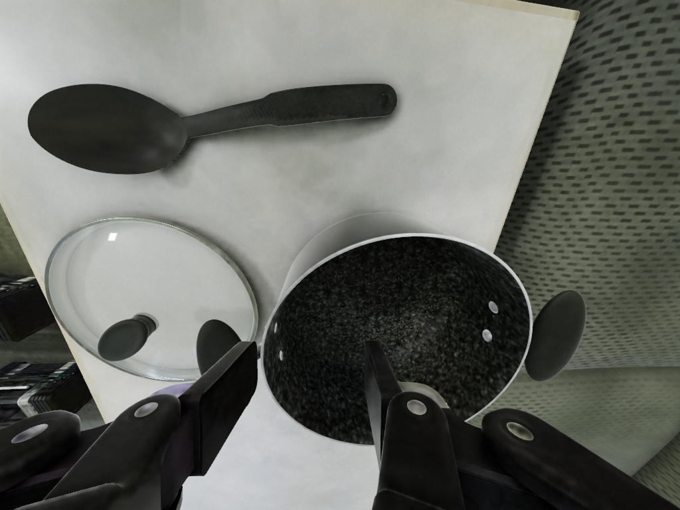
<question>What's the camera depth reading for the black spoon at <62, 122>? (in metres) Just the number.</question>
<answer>0.166</answer>
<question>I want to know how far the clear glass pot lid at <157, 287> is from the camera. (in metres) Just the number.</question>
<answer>0.220</answer>
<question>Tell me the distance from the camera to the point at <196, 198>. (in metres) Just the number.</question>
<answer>0.222</answer>
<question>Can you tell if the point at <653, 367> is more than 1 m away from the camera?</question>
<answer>No</answer>
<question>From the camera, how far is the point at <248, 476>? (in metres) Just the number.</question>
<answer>0.407</answer>
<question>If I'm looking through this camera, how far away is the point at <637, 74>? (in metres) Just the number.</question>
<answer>0.218</answer>
